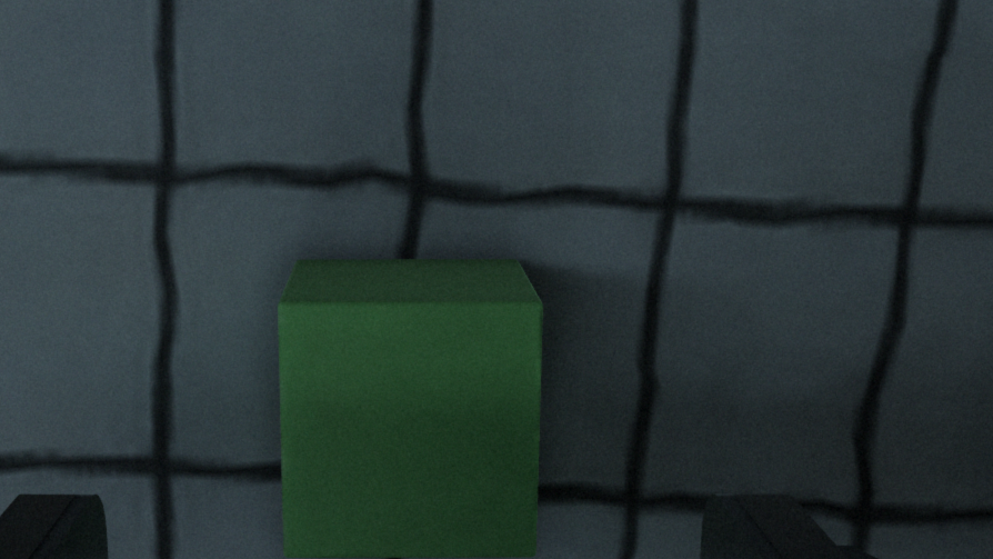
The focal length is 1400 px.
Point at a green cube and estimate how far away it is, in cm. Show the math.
Pixel: (412, 406)
Endpoints: (280, 408), (539, 408)
Apparent size = 539 - 280 = 259 px
Actual size: about 3.4 cm
Depth = focal length * actual size / apparent size = 1400 * 3.4 / 259 = 18.4 cm
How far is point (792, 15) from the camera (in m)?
0.208
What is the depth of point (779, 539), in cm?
11.2
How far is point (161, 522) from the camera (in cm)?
22.9
